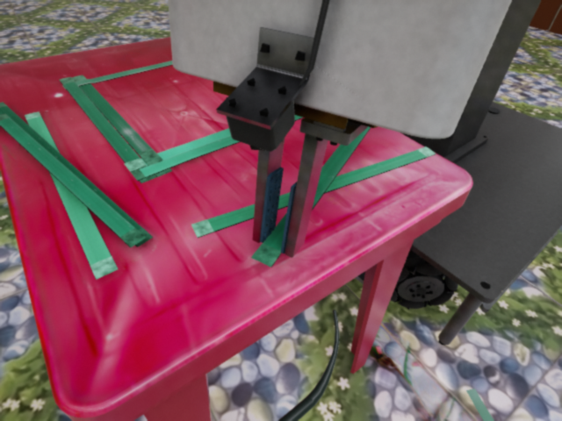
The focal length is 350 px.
Operator: What depth does the camera see pixel x=310, y=115 at? Tell me briefly.
Robot: In this image, the depth of pixel x=310, y=115 is roughly 17 cm.
Operator: How far back from the lens is the dark green strip located at x=75, y=184? Tell me briefly.
Robot: The camera is separated from the dark green strip located at x=75, y=184 by 31 cm.
Operator: Pixel x=310, y=115 and pixel x=434, y=278: distance? Tell me briefly.
Robot: From pixel x=310, y=115 to pixel x=434, y=278 it is 60 cm.
